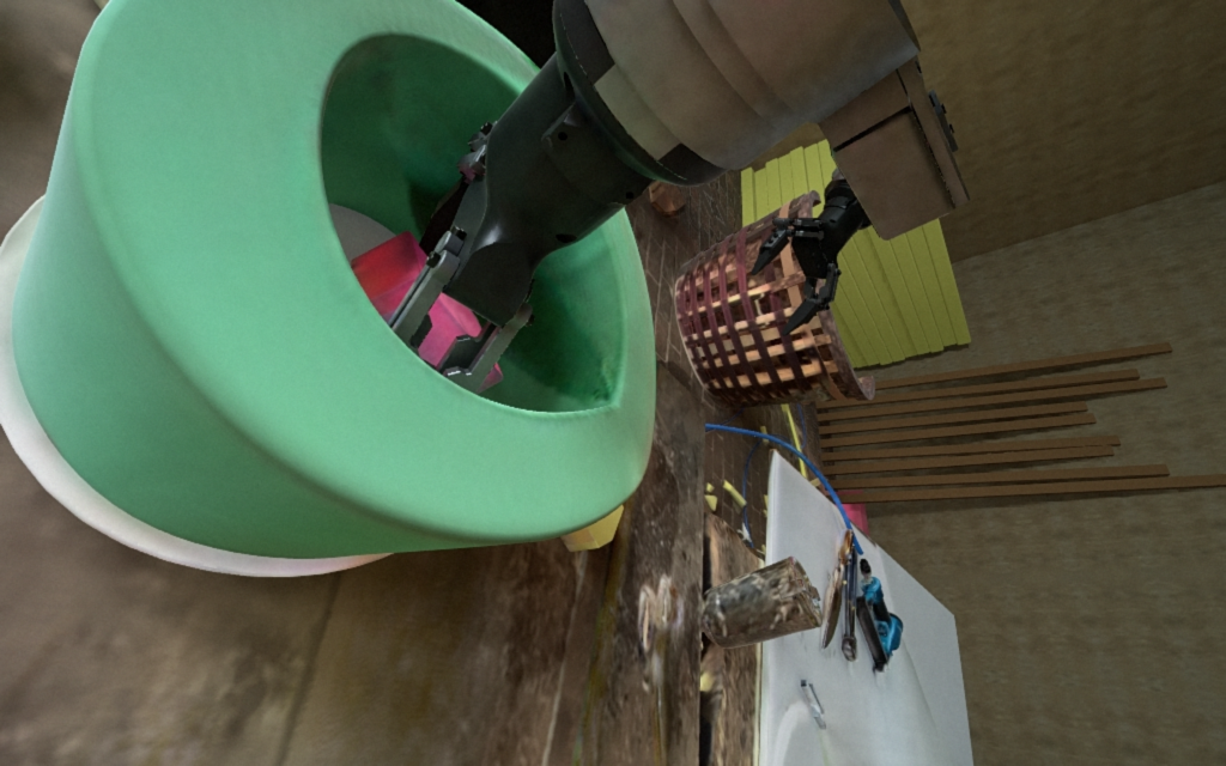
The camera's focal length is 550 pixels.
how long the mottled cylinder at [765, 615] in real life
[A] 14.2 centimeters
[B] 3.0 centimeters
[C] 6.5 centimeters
[A]
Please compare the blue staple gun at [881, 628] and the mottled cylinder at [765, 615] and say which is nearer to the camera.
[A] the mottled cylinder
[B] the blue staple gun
[A]
